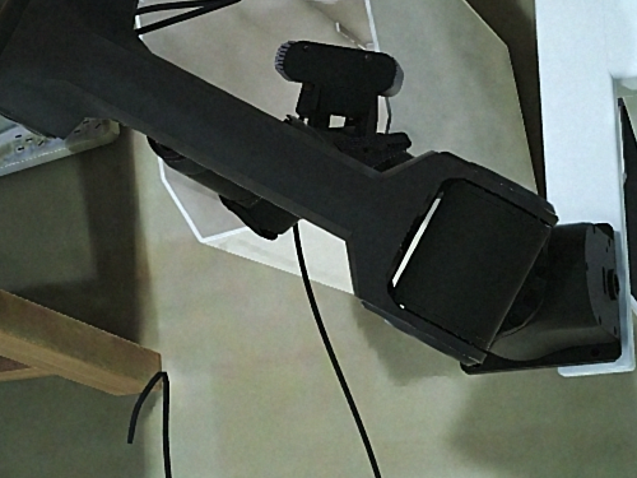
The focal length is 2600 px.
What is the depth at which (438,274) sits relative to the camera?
136.6 cm

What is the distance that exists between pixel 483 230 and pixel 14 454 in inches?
45.36

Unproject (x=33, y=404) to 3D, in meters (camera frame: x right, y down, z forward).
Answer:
(-0.267, 0.155, 2.439)

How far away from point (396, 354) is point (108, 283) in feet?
0.955

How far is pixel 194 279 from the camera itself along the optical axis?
2414 millimetres

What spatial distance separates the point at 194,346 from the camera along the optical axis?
2.401 meters

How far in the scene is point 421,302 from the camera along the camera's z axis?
1367 mm

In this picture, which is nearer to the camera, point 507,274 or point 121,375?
point 507,274

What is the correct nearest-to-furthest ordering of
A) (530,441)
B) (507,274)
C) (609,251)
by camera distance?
(507,274), (609,251), (530,441)

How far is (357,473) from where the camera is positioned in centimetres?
233.2

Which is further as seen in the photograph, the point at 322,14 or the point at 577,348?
the point at 322,14

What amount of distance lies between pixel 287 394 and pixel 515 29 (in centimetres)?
39.2

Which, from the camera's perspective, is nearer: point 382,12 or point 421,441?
point 382,12

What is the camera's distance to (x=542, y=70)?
1539mm

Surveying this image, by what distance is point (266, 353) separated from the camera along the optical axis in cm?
237.9

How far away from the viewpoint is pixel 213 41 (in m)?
2.093

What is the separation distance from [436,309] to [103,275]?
1110 mm

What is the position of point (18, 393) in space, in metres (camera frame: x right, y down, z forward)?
(-0.282, 0.145, 2.446)

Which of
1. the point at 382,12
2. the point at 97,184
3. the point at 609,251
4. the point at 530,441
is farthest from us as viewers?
the point at 97,184

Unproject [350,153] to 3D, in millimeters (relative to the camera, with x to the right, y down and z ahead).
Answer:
(22, -57, 1739)

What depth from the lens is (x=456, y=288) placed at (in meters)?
1.363

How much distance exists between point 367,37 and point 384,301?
1.027m

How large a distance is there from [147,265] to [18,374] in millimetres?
172
